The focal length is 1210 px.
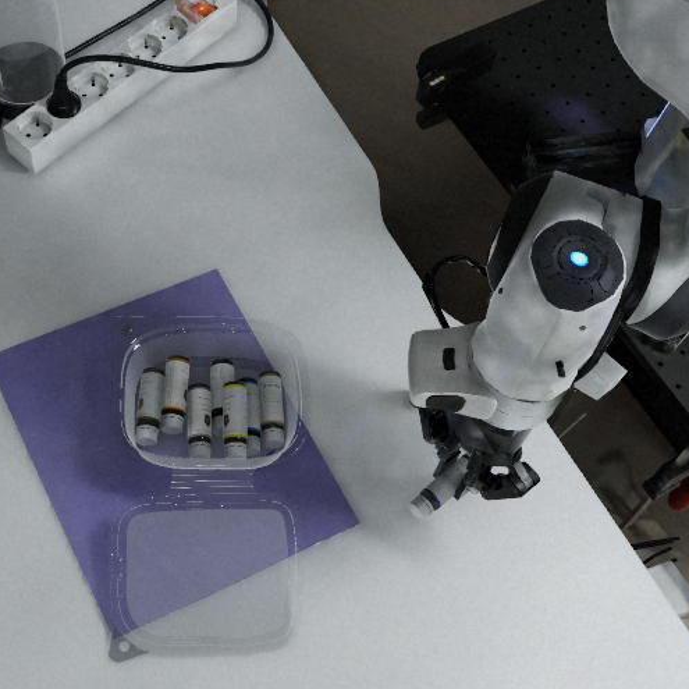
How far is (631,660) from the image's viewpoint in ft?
3.75

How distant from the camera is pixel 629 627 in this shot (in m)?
1.16

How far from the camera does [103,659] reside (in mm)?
1091

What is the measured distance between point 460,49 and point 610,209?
0.57m

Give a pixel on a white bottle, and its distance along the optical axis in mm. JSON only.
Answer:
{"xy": [233, 429], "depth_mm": 1168}

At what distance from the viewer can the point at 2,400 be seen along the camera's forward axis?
3.965 ft

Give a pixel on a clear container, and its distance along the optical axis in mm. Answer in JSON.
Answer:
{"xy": [17, 53], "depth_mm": 1286}

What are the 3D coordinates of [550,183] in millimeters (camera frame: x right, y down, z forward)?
(161, -126, 956)

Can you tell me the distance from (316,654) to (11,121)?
0.67 m

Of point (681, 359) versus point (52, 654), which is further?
point (681, 359)

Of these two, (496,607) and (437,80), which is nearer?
(496,607)

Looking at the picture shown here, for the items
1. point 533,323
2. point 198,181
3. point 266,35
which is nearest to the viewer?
point 533,323

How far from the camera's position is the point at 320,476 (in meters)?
1.20

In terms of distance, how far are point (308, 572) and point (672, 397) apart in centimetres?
42.3

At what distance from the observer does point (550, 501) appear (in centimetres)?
121.6

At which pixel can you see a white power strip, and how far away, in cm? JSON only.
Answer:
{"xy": [123, 80], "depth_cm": 137.3}

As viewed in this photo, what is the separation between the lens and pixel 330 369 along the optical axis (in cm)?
126.5

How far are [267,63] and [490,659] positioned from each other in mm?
750

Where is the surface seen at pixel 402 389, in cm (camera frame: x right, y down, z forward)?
(6.1, 4.7, 126.2)

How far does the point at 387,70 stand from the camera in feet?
8.10
